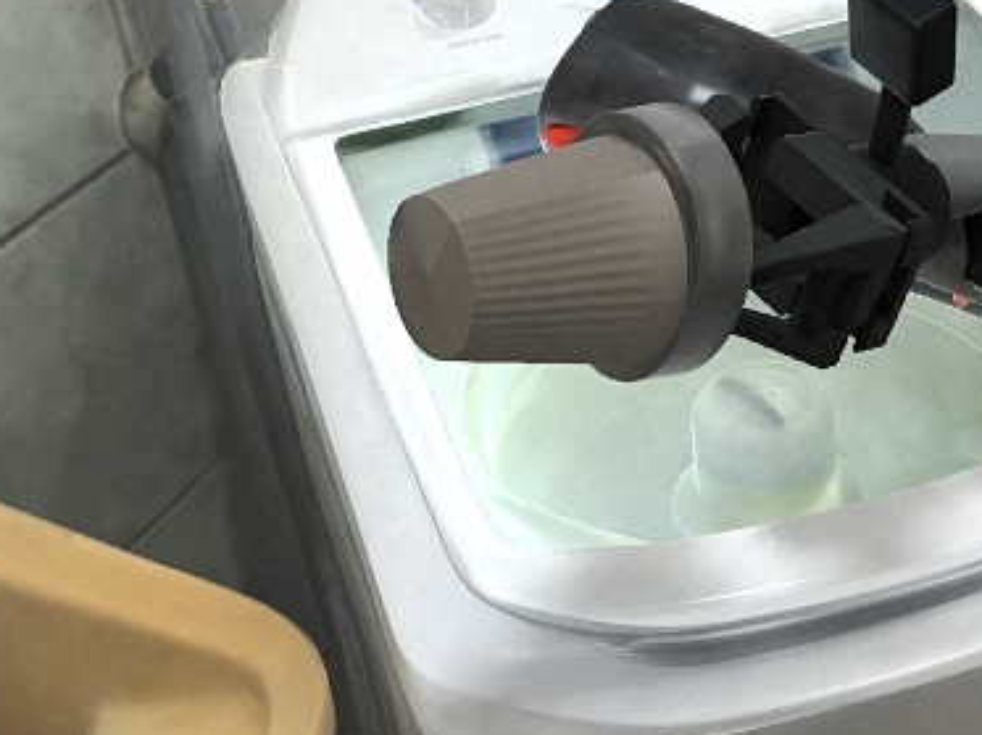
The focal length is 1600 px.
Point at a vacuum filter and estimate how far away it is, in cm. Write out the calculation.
Pixel: (504, 280)
Edges: (392, 293), (752, 221)
Apparent size = sqrt((752 - 392)**2 + (293 - 221)**2) = 367 px
True size ~ 12.9 cm
Distance = focal length * true size / apparent size = 1600 * 12.9 / 367 = 56.2 cm
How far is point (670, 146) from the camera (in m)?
0.558
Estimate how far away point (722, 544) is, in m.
0.772
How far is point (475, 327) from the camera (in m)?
0.529
